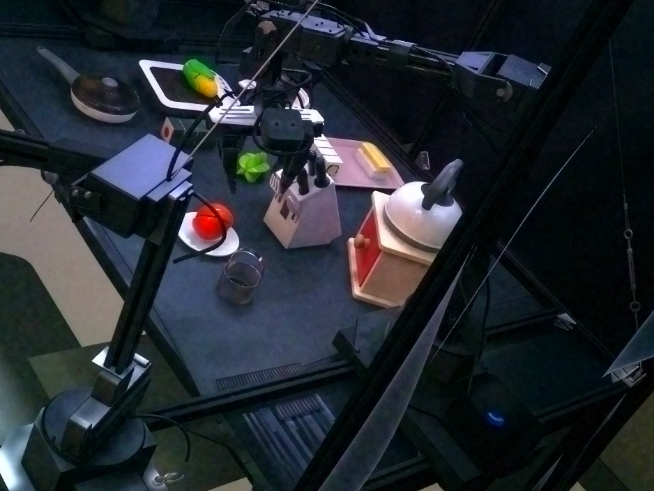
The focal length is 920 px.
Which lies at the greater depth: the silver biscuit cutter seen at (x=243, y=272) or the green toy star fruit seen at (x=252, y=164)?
the green toy star fruit
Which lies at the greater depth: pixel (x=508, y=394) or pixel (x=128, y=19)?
pixel (x=128, y=19)
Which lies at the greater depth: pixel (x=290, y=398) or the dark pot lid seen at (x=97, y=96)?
the dark pot lid seen at (x=97, y=96)
